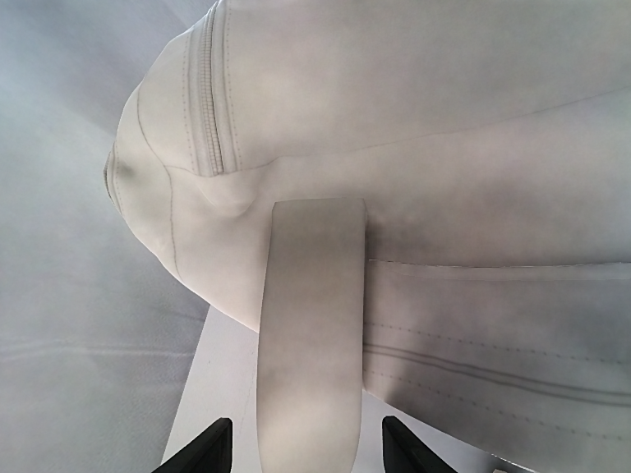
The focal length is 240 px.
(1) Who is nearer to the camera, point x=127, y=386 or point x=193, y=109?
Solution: point x=193, y=109
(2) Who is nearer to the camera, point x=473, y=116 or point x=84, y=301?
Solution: point x=473, y=116
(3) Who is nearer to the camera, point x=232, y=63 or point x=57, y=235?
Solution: point x=232, y=63
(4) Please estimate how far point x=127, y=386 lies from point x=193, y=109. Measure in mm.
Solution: 295
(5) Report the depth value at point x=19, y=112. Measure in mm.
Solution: 218
